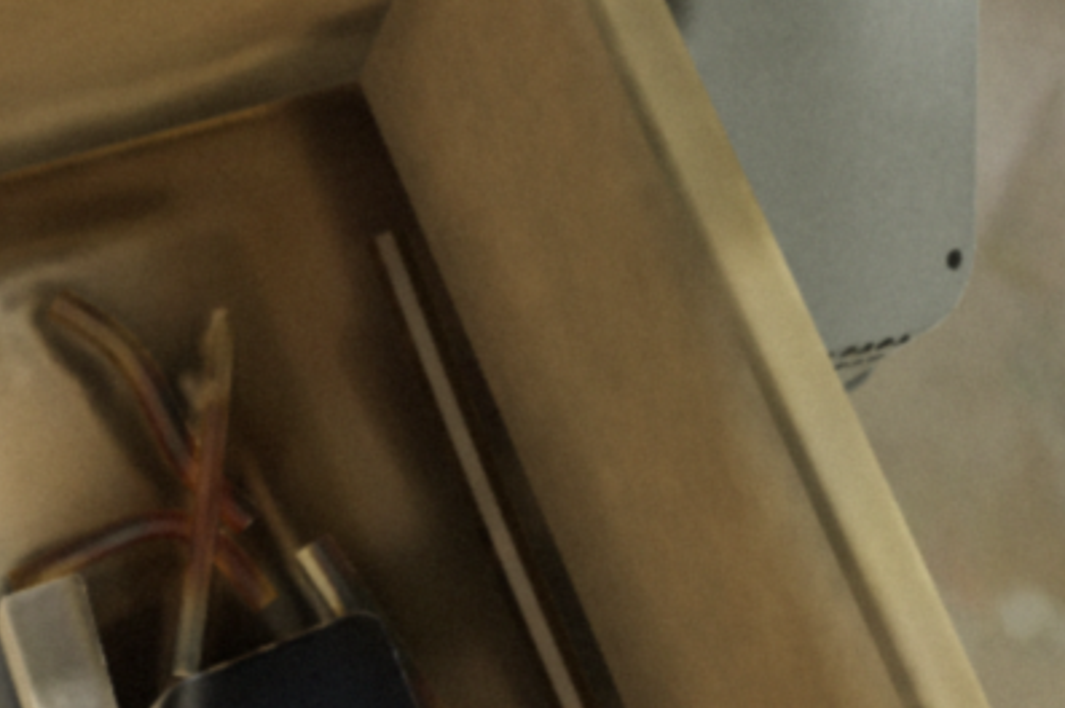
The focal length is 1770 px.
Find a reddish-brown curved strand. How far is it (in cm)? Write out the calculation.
Position in the image: (148, 398)
Edges: (61, 289), (198, 457)
Apparent size = √((198 - 61)² + (457 - 289)²) = 217 px
Physical size ≈ 3.1 cm
Depth = focal length × physical size / apparent size = 1770 × 3.1 / 217 = 25.3 cm
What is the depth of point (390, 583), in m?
0.27
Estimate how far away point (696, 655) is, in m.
0.24
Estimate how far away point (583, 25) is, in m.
0.21
